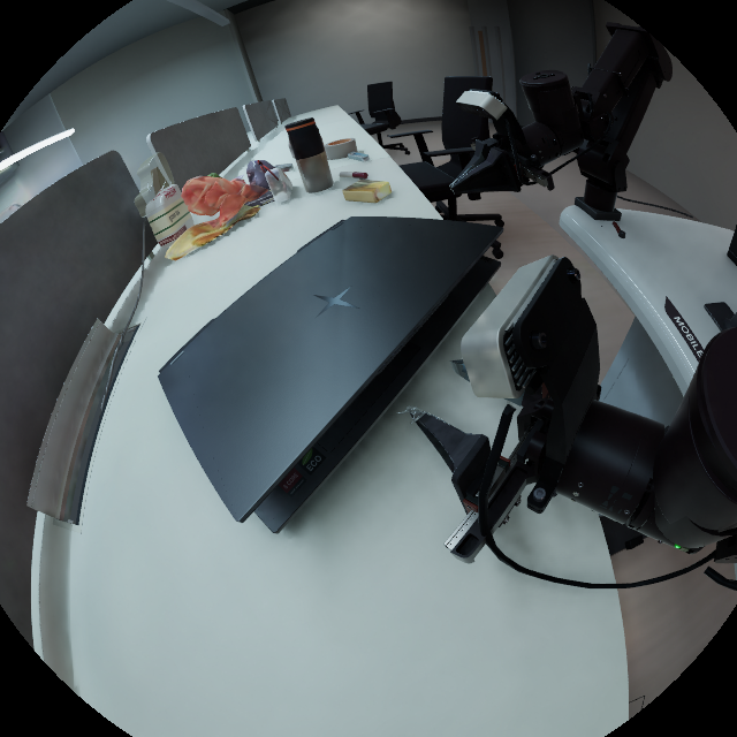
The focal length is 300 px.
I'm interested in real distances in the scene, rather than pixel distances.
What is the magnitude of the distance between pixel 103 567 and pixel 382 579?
0.317m

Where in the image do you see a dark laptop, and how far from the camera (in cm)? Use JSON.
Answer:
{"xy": [308, 371], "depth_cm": 21.8}

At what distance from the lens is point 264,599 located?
0.568 feet

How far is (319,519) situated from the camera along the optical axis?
208 millimetres

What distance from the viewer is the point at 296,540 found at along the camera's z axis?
7.88 inches

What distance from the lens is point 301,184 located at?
67.9 centimetres

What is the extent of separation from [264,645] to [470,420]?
0.809ft

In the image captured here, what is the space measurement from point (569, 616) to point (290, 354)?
297 mm

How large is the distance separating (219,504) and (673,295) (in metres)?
0.587

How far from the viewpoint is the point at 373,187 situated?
0.503m

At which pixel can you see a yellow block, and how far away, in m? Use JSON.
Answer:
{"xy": [371, 195], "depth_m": 0.495}

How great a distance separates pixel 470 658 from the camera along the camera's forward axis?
0.415 ft

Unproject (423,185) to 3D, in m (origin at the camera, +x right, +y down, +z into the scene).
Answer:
(0.255, -0.851, 1.214)

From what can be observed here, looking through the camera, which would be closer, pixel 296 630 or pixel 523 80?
pixel 296 630

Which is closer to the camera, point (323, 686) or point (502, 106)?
point (323, 686)

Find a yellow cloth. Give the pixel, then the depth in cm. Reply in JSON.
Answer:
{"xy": [189, 237], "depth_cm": 56.2}

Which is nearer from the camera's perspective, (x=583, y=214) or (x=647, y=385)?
(x=583, y=214)

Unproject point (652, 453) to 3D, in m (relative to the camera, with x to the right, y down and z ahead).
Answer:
(0.128, 0.038, 0.089)

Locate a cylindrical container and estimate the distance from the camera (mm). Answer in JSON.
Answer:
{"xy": [316, 175], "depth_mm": 568}

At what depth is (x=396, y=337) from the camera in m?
0.213

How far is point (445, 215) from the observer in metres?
1.642
